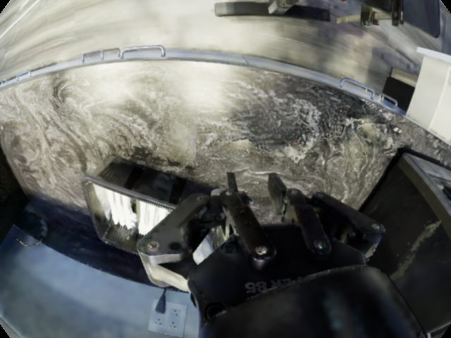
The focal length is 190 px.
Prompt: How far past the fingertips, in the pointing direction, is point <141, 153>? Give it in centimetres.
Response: 15.8

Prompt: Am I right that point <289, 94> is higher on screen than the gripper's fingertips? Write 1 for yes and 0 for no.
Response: 1

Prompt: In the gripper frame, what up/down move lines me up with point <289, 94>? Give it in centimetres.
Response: 8.4 up

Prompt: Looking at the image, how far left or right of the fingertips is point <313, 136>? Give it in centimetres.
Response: 12.4 to the right

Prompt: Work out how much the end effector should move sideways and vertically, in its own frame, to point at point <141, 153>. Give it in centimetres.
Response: 16.8 to the left; 1.5 down

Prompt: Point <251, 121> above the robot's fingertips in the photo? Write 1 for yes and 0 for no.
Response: 1

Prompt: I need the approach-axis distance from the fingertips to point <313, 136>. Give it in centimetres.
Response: 12.2

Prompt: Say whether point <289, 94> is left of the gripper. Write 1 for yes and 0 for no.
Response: 0

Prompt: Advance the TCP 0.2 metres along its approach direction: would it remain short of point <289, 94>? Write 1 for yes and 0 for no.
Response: 0

